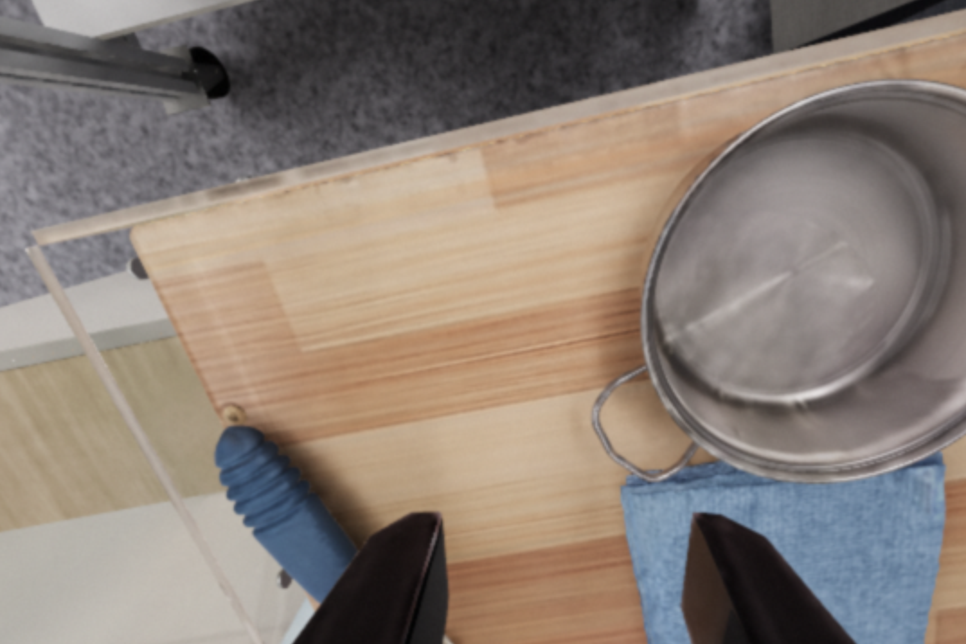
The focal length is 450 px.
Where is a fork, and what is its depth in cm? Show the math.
Pixel: (268, 493)
Endpoints: (252, 533), (309, 484)
Apparent size = sqrt((309 - 252)**2 + (533 - 484)**2) = 75 px
True size ~ 2.4 cm
Depth = focal length * true size / apparent size = 450 * 2.4 / 75 = 14.4 cm
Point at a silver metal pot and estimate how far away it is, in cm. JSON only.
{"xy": [779, 346], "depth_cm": 14.0}
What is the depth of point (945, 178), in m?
0.120
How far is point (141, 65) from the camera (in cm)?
47.3
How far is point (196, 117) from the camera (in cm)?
61.9
